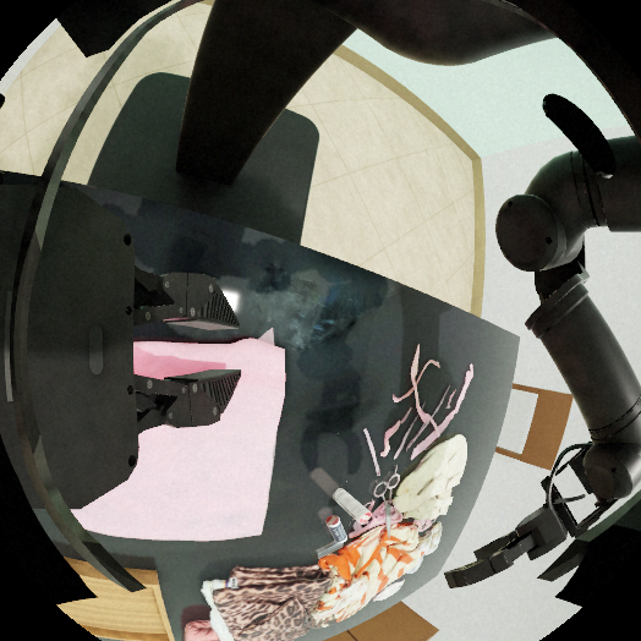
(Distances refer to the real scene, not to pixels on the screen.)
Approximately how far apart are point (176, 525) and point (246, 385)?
0.639 ft

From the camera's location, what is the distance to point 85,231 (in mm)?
50

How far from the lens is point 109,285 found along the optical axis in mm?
61

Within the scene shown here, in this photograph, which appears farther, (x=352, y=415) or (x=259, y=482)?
(x=352, y=415)

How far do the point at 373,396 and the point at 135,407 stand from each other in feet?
1.009

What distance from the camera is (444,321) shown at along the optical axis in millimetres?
410

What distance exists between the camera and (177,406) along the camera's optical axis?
0.114 metres

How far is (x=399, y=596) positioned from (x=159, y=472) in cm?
86.7

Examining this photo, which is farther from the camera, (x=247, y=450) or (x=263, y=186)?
(x=263, y=186)

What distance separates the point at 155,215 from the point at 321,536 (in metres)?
0.454

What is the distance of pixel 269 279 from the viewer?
25.7 cm

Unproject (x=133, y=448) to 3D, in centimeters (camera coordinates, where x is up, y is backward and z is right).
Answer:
(-4.0, -6.4, -5.7)

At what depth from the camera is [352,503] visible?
0.292m

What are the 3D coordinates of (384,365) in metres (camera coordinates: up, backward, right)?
(-0.058, -0.344, 0.083)

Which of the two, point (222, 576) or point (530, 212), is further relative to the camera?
point (222, 576)

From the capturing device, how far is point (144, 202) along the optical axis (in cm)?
18.9

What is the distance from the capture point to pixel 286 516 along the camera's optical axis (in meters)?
0.285
